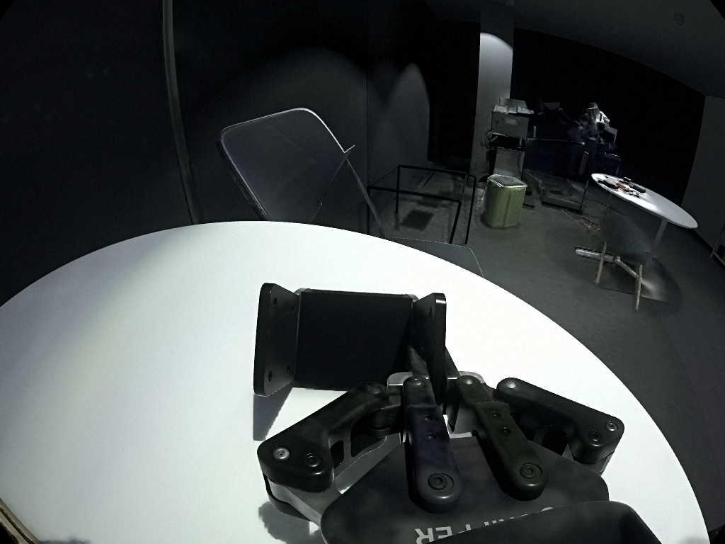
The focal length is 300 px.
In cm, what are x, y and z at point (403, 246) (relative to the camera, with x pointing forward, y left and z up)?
(36.0, -4.9, 3.0)

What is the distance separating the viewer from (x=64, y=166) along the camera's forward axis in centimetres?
47.4

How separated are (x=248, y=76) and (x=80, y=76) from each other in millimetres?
674

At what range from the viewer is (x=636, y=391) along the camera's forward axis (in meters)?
1.170

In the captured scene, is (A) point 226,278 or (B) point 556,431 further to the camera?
(A) point 226,278

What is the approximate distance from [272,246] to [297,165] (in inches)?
13.50

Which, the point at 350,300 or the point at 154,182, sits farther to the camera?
the point at 154,182

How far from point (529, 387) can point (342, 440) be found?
78mm

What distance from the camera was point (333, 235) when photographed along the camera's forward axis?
385mm

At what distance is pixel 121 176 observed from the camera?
64.8 centimetres

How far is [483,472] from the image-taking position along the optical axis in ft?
0.228

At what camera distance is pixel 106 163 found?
23.25 inches

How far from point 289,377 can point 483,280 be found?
0.220 m

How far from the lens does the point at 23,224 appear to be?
1.320ft

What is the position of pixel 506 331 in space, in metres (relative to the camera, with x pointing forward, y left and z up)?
(0.241, -0.125, -0.051)

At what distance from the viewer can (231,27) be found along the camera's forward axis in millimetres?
792

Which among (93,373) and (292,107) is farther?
(292,107)
